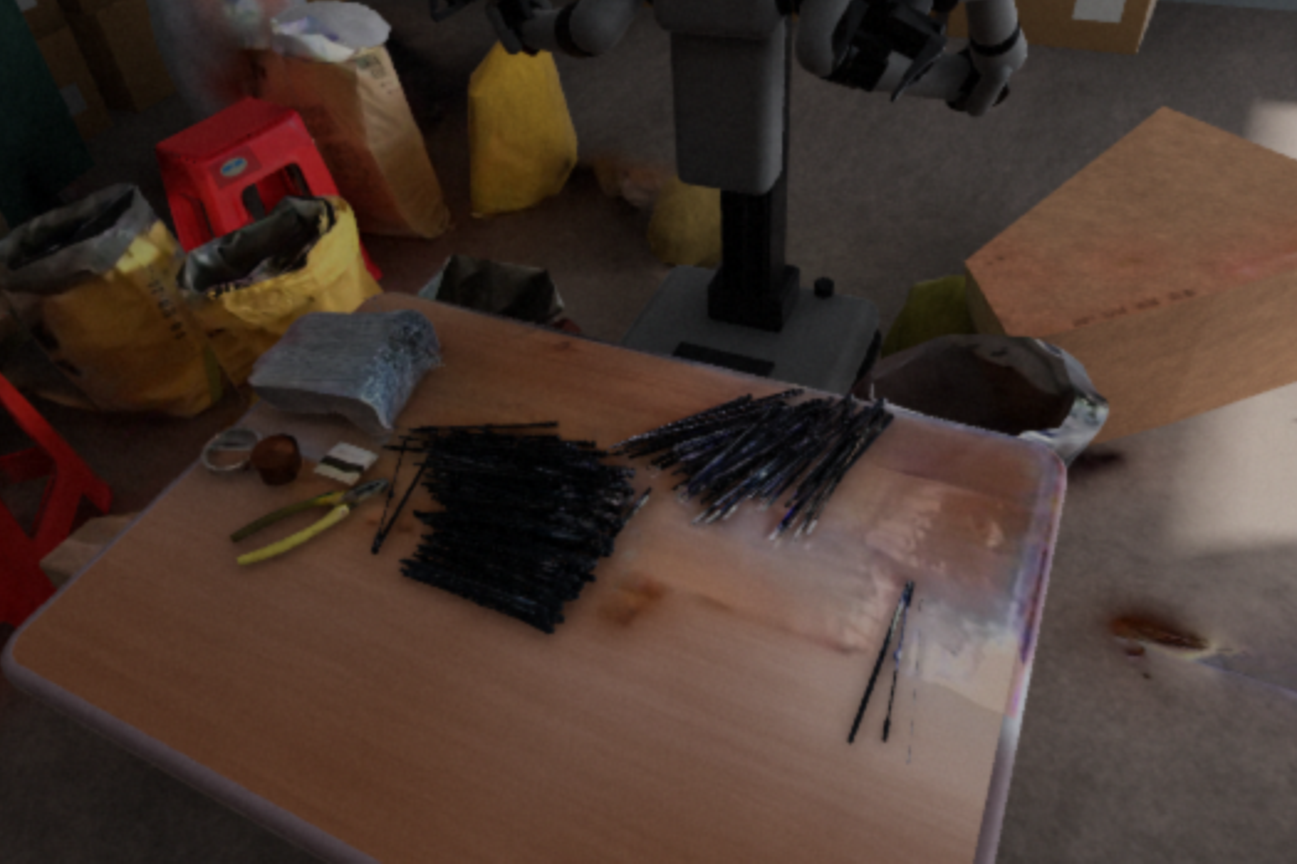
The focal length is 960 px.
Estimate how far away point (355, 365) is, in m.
1.220
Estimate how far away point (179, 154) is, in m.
2.207
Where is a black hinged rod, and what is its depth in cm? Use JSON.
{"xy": [907, 592], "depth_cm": 96.8}
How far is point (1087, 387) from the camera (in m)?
1.351
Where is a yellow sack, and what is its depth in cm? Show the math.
Position in the image: (105, 278)
Edge pixels: (56, 208), (182, 418)
Size in pixels = √((182 - 56)² + (418 - 208)²) = 245 px
True size ≈ 54.8 cm
Distance = focal length · true size / size in pixels = 960 · 54.8 / 245 = 214.7 cm
